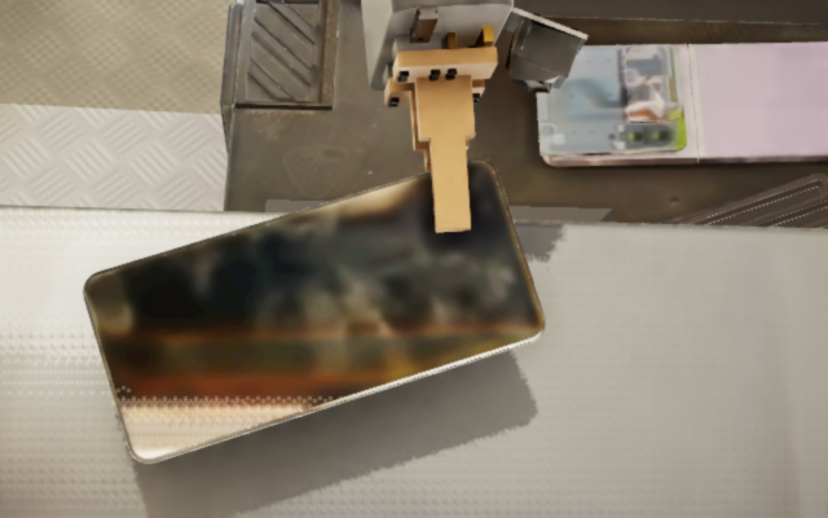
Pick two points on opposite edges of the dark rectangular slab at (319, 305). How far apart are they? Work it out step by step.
Actual span ~ 16.6 cm
Opposite edges: (106, 373), (520, 242)
Apparent span = sqrt((520 - 106)**2 + (373 - 242)**2) = 434 px
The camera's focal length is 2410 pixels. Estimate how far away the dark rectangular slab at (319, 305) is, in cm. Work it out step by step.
Distance from the camera = focal length * actual span / apparent span = 2410 * 16.6 / 434 = 92.2 cm
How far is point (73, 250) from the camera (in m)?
0.99
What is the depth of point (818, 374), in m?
0.96
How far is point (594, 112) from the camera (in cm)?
129.2
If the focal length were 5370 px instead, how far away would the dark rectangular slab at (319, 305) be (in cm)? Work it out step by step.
Distance from the camera = focal length * actual span / apparent span = 5370 * 16.6 / 434 = 205.4 cm
